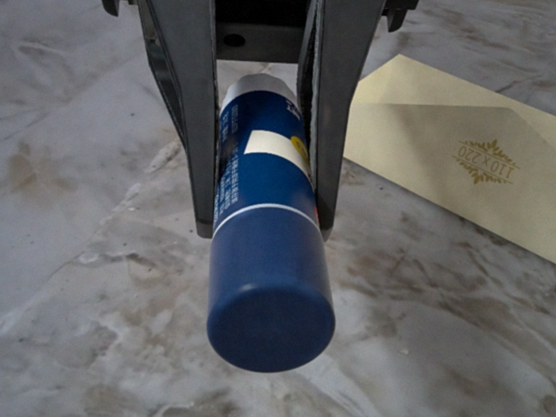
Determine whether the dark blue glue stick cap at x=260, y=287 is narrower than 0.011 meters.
no
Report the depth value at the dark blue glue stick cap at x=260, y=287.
The camera is 0.13 meters from the dark blue glue stick cap at x=260, y=287.
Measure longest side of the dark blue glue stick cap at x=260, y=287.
It comes to about 0.04 meters.
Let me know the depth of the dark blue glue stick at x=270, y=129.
It's roughly 0.17 meters from the lens.
